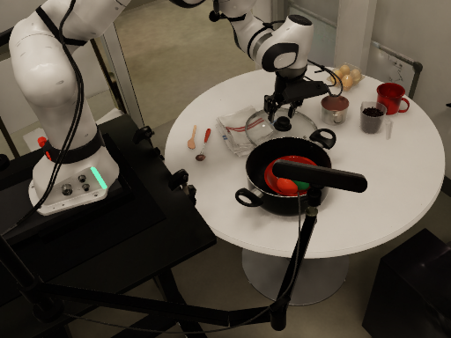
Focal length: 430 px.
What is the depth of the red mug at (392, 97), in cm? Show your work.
Real size ≈ 10.9 cm
Edges: (389, 82), (395, 113)
Size in pixels = √((395 - 389)² + (113 - 82)²) = 32 px
Depth = focal length × real size / size in pixels = 430 × 10.9 / 32 = 146.5 cm
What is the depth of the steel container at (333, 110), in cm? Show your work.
Real size ≈ 8.9 cm
Edges: (320, 110), (347, 110)
Size in pixels = 347 - 320 = 27 px
Depth = focal length × real size / size in pixels = 430 × 8.9 / 27 = 141.7 cm
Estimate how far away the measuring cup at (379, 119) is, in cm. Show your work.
Real size ≈ 10.4 cm
Edges: (360, 117), (393, 122)
Size in pixels = √((393 - 360)² + (122 - 117)²) = 33 px
Depth = focal length × real size / size in pixels = 430 × 10.4 / 33 = 135.5 cm
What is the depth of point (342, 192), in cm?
126.6
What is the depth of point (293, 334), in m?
1.709
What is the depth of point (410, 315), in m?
1.366
